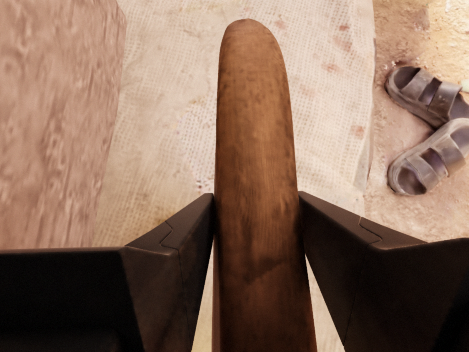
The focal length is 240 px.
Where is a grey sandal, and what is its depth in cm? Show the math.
Pixel: (433, 153)
Endpoints: (422, 142), (443, 178)
Size in the image = √((443 - 422)² + (178 - 142)²) = 42 px
True size ≈ 11.0 cm
Depth = focal length × true size / size in the image = 240 × 11.0 / 42 = 62.9 cm
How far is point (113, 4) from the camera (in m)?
0.30
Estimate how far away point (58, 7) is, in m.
0.21
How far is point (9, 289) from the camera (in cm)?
3.5
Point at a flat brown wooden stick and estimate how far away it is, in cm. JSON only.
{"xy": [259, 174], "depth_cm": 9.2}
